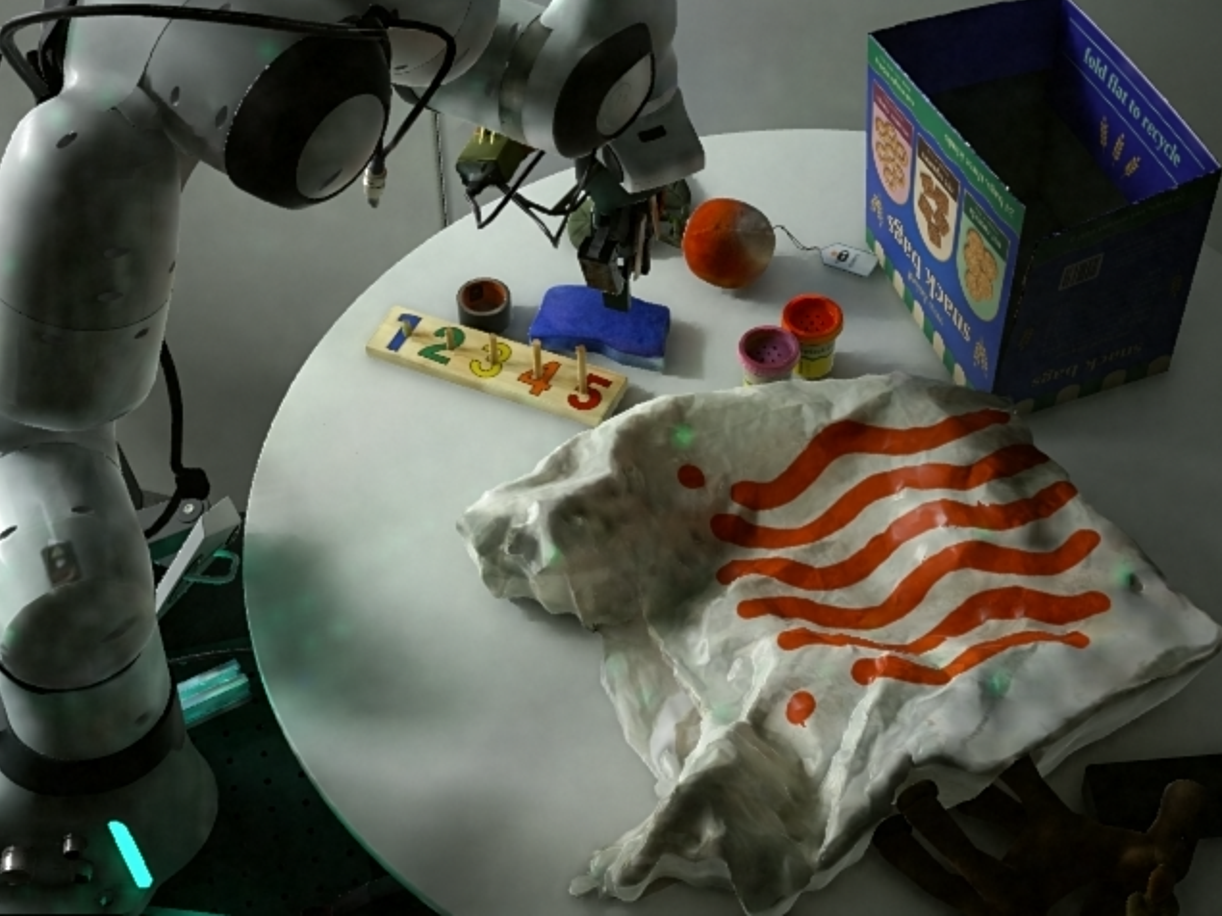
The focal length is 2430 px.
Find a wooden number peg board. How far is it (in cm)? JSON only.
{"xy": [572, 387], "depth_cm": 199.7}
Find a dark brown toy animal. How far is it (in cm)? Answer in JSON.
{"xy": [1149, 863], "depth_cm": 163.2}
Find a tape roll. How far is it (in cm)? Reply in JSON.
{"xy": [480, 320], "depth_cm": 204.4}
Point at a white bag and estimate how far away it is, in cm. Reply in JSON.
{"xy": [791, 564], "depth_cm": 181.4}
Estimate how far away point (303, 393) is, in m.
2.017
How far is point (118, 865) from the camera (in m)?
1.690
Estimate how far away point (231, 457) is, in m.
3.248
